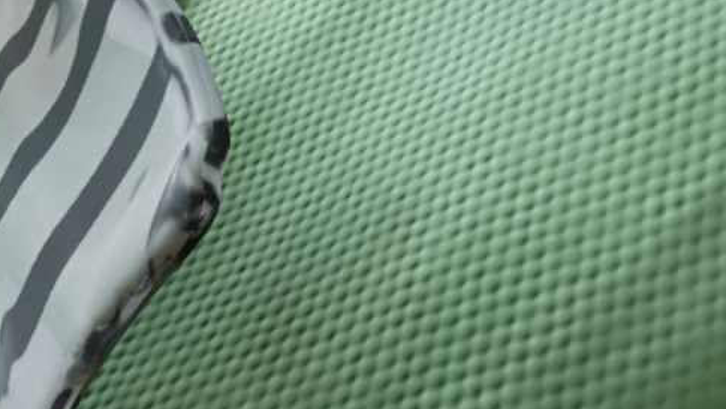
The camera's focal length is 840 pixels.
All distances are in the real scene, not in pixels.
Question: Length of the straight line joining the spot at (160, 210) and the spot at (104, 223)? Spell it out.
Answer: thirty-one millimetres

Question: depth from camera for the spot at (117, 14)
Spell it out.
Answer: two hundred four millimetres

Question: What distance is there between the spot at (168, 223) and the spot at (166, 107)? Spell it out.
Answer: thirty-two millimetres

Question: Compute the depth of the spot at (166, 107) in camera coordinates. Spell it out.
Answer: one hundred ninety millimetres

